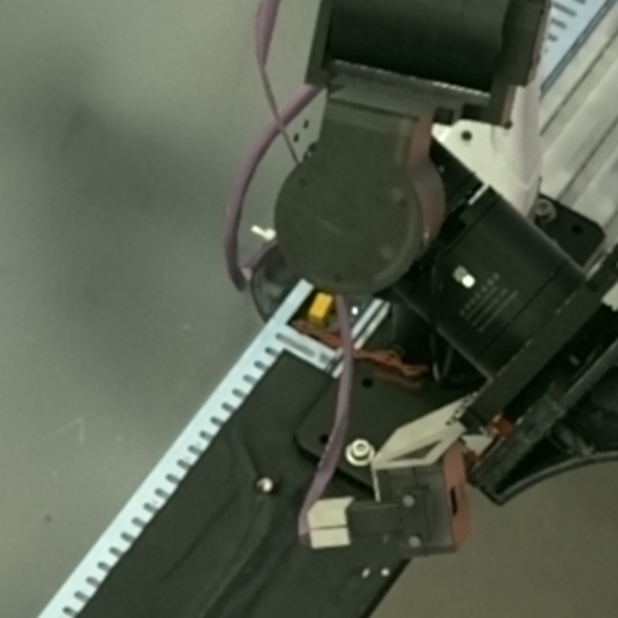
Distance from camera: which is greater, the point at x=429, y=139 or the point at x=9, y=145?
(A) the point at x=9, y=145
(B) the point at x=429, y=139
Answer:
(A) the point at x=9, y=145
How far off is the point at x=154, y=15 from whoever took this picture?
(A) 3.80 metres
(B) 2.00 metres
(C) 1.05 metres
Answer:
(B) 2.00 metres
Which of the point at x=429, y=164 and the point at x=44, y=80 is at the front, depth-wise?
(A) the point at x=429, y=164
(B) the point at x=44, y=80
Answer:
(A) the point at x=429, y=164
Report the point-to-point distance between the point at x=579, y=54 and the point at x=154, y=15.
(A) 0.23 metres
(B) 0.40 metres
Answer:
(A) 0.23 metres
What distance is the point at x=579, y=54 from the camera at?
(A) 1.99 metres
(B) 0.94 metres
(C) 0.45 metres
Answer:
(A) 1.99 metres
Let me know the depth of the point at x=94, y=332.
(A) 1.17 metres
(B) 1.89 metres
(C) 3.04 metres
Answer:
(B) 1.89 metres
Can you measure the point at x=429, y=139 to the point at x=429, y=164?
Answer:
0.01 metres
